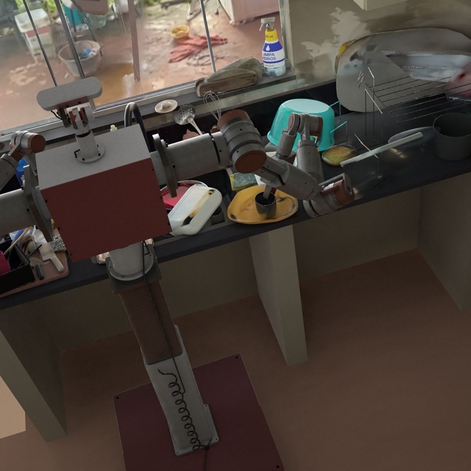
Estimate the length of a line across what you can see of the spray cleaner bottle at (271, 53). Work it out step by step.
True span ≈ 8.7 cm
Opposite edges: (262, 54), (284, 52)
Span in pixels = √((284 - 262)² + (54 - 52)²) = 22 px
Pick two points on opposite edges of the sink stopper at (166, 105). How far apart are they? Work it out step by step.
True span ≈ 9.4 cm
Opposite edges: (155, 110), (177, 102)
Span in pixels = √((177 - 155)² + (110 - 102)²) = 23 px
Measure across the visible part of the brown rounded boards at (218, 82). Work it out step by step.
True span ≈ 24.5 cm
Opposite edges: (196, 88), (256, 73)
Span in pixels = √((256 - 196)² + (88 - 73)²) = 62 px
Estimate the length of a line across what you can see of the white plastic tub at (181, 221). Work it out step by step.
True span ≈ 23.3 cm
Opposite edges: (173, 235), (211, 187)
Span in pixels = √((211 - 173)² + (235 - 187)²) = 61 px
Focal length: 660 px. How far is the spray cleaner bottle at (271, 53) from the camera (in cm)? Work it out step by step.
Distance from the camera = focal length · true span / span in pixels = 660 · 8.7 / 22 = 261.0 cm
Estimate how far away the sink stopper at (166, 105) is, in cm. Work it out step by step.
Distance from the camera = focal length · true span / span in pixels = 660 · 9.4 / 23 = 269.7 cm
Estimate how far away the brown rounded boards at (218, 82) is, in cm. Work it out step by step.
Distance from the camera = focal length · true span / span in pixels = 660 · 24.5 / 62 = 260.8 cm
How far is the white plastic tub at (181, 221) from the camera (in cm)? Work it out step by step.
Distance from the camera = focal length · true span / span in pixels = 660 · 23.3 / 61 = 252.1 cm
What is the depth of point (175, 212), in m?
2.457
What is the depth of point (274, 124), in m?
2.619
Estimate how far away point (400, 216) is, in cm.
338.1
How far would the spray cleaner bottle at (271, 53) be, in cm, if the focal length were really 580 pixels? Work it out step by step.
Distance from the camera = focal length · true span / span in pixels = 580 · 8.7 / 22 = 229.4 cm
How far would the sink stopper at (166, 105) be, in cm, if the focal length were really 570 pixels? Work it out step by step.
Distance from the camera = focal length · true span / span in pixels = 570 · 9.4 / 23 = 233.0 cm
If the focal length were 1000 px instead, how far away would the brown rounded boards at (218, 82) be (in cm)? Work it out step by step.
Distance from the camera = focal length · true span / span in pixels = 1000 · 24.5 / 62 = 395.2 cm
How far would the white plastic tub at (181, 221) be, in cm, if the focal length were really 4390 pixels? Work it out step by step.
Distance from the camera = focal length · true span / span in pixels = 4390 · 23.3 / 61 = 1676.8 cm
